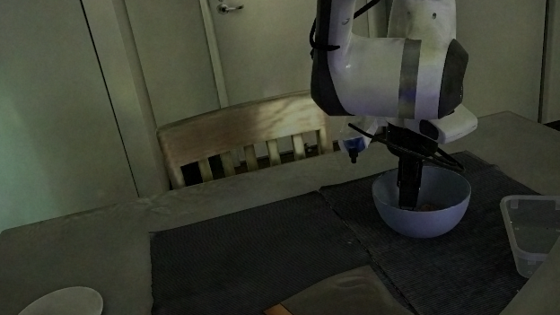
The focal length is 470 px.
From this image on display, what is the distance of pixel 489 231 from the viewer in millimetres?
759

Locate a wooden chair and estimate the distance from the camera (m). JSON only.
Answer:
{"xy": [290, 109], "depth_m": 1.142}

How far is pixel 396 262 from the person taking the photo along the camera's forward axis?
0.718 m

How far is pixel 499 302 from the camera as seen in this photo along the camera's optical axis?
2.039ft

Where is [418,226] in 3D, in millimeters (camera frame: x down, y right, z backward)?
(103, 207, -716)

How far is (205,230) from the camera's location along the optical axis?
2.846 feet

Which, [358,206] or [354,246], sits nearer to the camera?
[354,246]

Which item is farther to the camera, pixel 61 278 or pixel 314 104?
pixel 314 104

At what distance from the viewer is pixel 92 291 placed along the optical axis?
28.79 inches

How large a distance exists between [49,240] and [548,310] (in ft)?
3.243

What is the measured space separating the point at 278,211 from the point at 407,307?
0.327m

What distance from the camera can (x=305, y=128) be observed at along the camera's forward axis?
3.791 ft

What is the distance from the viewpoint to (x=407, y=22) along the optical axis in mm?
576

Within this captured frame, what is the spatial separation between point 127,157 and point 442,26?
1908 millimetres

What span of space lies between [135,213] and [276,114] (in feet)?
1.321

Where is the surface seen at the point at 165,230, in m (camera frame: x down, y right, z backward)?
(0.138, -0.217, -0.885)

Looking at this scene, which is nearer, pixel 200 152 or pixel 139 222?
pixel 139 222

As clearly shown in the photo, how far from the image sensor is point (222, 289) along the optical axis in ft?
2.335
